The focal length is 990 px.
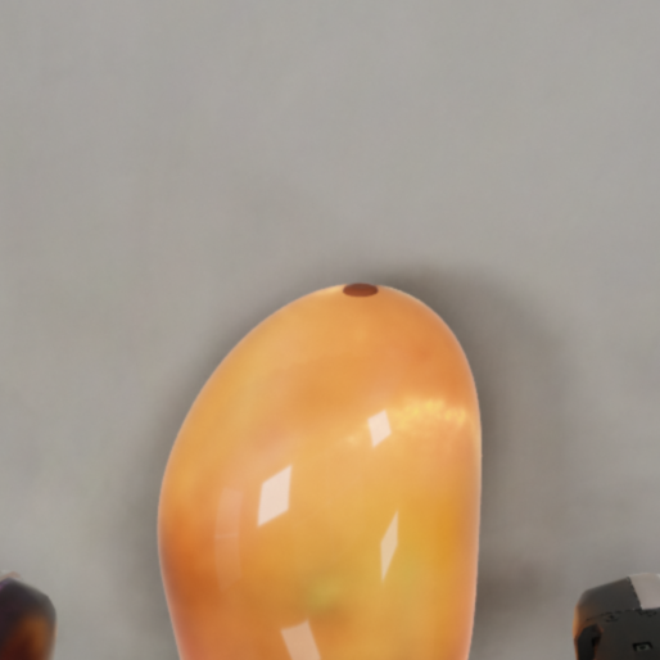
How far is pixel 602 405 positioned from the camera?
220 mm

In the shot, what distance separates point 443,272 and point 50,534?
124 mm

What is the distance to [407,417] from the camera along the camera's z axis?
17.9cm

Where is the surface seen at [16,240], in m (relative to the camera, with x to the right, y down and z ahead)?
(-0.075, -0.021, 0.235)

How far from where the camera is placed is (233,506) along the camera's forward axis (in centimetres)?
18.3

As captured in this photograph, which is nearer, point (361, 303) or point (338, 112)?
point (361, 303)

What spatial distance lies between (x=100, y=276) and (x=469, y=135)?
0.303 feet

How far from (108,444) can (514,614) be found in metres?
0.108

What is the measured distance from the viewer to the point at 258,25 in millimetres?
209

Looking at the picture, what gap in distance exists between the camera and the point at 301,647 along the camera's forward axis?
0.186 metres

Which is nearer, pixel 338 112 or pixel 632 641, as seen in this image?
pixel 632 641

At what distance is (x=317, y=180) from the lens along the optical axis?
0.712 feet

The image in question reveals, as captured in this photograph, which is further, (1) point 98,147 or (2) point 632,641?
(1) point 98,147

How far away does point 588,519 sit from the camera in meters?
0.229

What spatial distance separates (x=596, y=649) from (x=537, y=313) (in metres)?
0.075

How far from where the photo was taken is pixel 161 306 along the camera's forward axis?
233 millimetres

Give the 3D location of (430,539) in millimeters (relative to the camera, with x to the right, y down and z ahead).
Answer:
(19, 39, 184)
